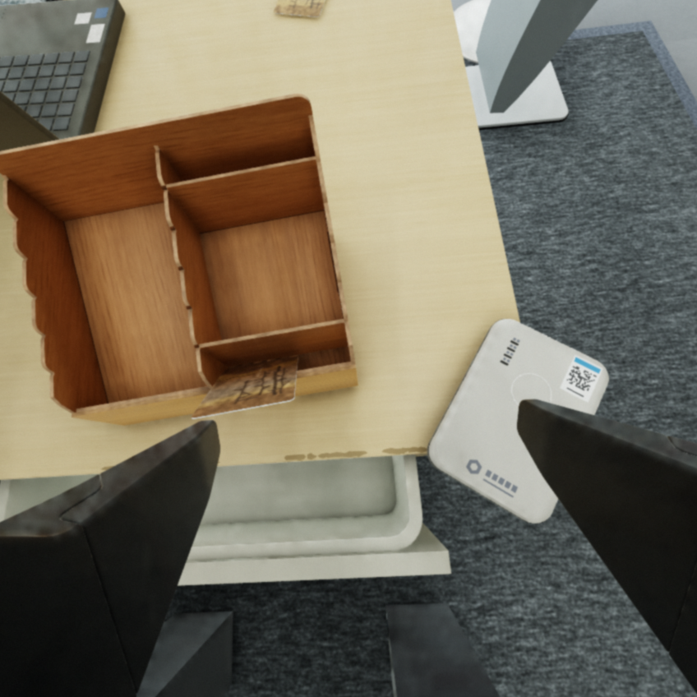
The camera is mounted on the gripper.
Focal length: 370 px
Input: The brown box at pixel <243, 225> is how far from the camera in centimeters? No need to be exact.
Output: 26
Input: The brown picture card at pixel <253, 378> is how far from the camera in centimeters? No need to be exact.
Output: 24
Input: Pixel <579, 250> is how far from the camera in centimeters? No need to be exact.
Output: 110
